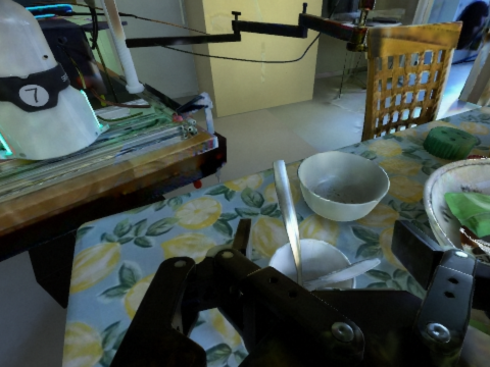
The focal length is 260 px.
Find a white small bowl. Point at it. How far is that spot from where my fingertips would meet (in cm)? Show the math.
Where the fingertips would meet: pixel (318, 225), depth ≈ 17.0 cm
White small bowl: pixel (322, 185), depth ≈ 49.3 cm
Ahead = object depth - fingertip depth = 49.3 - 17.0 = 32.3 cm
Right of the fingertips ≈ 6.2 cm
Down from the fingertips ≈ -2.4 cm
Straight-line distance = √(ahead² + right² + down²) = √(32.3² + 6.2² + (-2.4)²) = 33.0 cm
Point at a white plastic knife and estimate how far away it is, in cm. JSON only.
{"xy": [365, 265], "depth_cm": 22.0}
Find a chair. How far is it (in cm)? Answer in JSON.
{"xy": [383, 47], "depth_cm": 82.7}
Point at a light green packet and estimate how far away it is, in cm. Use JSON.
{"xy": [468, 204], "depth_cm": 40.6}
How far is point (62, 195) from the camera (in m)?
0.475
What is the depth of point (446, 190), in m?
0.433
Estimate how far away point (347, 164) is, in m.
0.487
